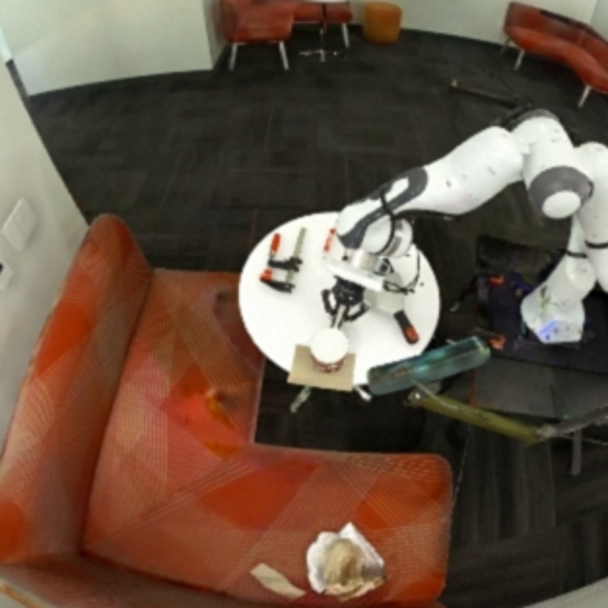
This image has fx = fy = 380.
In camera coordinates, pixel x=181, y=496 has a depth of 1.04 m.
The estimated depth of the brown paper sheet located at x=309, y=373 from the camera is 0.97 m.
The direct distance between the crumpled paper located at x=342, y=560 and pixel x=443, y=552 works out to 0.32 m.
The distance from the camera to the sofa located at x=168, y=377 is 1.23 m.
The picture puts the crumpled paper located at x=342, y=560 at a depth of 0.94 m.
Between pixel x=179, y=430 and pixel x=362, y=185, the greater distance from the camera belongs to pixel x=362, y=185.
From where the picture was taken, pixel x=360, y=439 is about 1.58 m away.
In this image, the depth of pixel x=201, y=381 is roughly 1.23 m.
